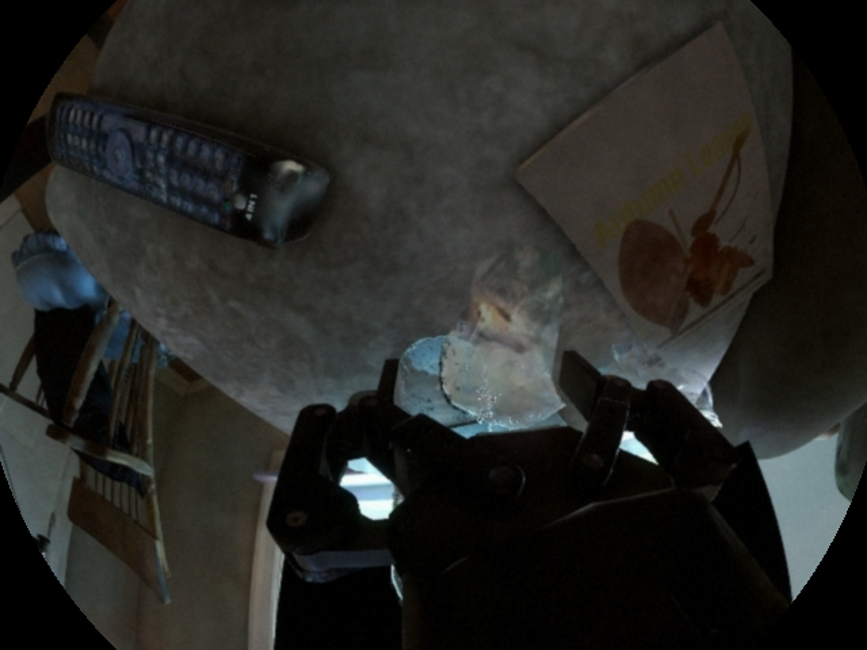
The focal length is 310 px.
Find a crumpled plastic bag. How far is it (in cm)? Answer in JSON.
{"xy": [487, 345], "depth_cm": 16.2}
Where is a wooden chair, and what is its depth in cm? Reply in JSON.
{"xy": [137, 398], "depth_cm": 38.4}
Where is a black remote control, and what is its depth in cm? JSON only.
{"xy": [161, 161], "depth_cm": 8.8}
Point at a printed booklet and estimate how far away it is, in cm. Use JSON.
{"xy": [690, 210], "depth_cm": 13.1}
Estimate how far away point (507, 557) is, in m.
0.036
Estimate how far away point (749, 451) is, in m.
0.188
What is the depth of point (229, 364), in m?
0.246
